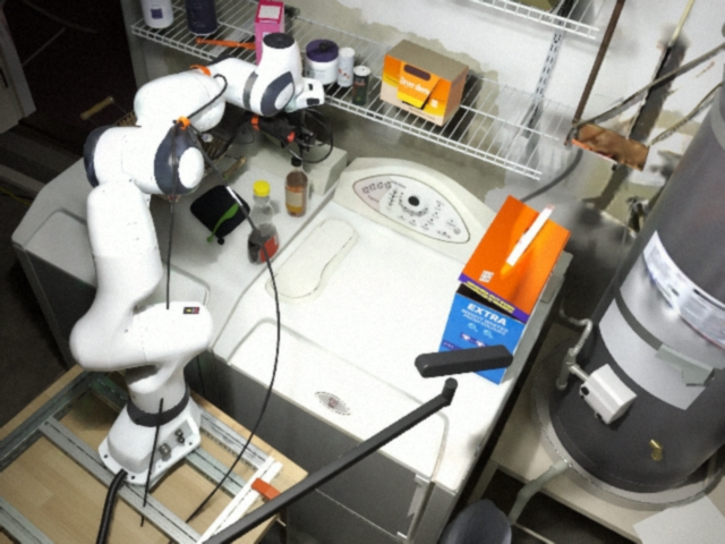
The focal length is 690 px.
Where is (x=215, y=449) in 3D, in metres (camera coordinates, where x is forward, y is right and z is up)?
(1.552, -0.332, -0.401)

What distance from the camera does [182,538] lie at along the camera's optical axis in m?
1.382

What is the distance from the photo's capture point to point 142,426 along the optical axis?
4.618ft

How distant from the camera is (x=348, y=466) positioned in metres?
1.096

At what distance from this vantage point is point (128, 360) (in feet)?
4.049

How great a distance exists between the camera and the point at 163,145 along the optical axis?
112.1cm

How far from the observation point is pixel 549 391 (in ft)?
7.228

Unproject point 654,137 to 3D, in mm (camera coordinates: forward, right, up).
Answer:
(1807, 768, 354)

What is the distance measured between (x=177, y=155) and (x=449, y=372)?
0.571m

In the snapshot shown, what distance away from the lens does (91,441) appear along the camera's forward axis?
153.8 cm

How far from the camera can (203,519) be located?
144.7 cm

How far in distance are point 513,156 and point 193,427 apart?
120.4 cm

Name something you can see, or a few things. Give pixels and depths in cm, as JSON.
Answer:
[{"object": "detergent dispenser lid", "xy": [312, 252], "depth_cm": 182.0}, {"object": "small dark cylinder", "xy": [360, 77], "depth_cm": 169.7}, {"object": "detergent box", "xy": [519, 238], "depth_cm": 152.7}, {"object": "dark pot holder", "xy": [206, 207], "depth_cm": 190.1}]

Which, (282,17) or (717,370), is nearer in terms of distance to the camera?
(717,370)

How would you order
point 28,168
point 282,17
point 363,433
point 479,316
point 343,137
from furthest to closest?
1. point 28,168
2. point 343,137
3. point 282,17
4. point 363,433
5. point 479,316

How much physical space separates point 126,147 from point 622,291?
1.193m

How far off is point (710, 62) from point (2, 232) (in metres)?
2.767

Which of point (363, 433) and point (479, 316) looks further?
point (363, 433)
